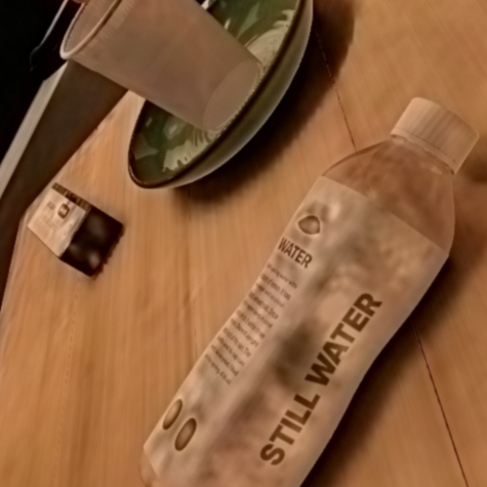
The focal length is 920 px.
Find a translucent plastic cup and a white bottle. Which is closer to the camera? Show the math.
Translucent plastic cup: pixel (127, 39), depth ≈ 60.8 cm
White bottle: pixel (349, 224), depth ≈ 38.3 cm
Comparison: 38.3 < 60.8
Answer: white bottle
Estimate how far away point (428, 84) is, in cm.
49.6
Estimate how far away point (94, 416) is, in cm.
61.3
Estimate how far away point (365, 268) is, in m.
0.382
